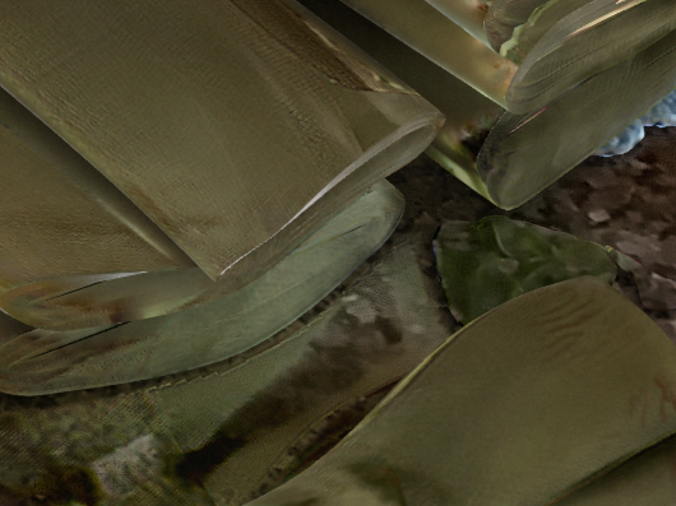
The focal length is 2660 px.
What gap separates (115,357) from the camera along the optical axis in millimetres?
1053

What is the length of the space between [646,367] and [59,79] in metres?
0.247

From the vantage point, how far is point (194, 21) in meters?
1.036

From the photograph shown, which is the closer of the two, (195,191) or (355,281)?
(195,191)

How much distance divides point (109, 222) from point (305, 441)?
0.389 ft

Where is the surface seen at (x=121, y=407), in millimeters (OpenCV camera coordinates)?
(-85, 61, 1049)

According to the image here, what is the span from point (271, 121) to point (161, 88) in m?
0.044

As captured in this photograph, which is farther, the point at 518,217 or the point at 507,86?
the point at 518,217

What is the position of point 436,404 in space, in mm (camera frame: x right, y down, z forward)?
(36, 56, 980)

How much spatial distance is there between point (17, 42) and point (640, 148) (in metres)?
0.290

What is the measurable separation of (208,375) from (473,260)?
123 mm

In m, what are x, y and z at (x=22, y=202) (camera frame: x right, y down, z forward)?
(-0.119, -0.019, 1.006)

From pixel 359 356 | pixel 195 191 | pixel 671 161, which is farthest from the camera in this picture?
pixel 671 161

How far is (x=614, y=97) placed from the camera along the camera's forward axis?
1127mm

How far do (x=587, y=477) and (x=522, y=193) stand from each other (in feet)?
0.570

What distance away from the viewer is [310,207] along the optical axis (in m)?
1.012

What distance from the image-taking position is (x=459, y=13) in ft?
3.296

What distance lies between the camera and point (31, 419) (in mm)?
1043

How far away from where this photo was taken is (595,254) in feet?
3.624

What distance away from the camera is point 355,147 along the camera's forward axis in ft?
3.313

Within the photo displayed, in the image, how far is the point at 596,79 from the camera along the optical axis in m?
1.113

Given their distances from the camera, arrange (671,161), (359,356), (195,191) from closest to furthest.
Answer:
(195,191)
(359,356)
(671,161)

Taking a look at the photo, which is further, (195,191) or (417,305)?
(417,305)
